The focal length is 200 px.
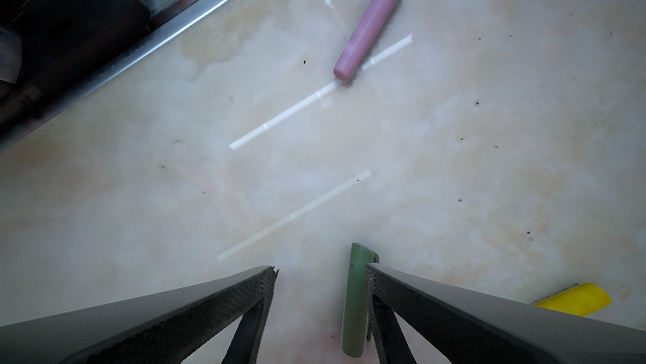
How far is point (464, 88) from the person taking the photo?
11.2cm

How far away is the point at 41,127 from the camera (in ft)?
0.41

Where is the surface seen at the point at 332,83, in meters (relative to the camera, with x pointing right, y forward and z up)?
(0.006, 0.116, 0.057)

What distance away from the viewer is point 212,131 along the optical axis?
120 millimetres

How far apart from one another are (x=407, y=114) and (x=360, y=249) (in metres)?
0.08

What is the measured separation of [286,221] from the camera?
0.391 feet

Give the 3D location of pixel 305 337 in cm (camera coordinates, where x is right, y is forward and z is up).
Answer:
(-1.1, 12.0, -9.2)

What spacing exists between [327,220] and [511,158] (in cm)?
10.8

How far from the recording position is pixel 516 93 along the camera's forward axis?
0.11 metres

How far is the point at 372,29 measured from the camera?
0.340 feet

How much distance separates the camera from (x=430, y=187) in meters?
0.11

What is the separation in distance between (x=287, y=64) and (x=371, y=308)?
0.13m

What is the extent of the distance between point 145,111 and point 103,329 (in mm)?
140

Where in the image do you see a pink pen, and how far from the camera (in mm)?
(354, 52), 104 mm

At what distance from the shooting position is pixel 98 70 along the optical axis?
0.12 metres
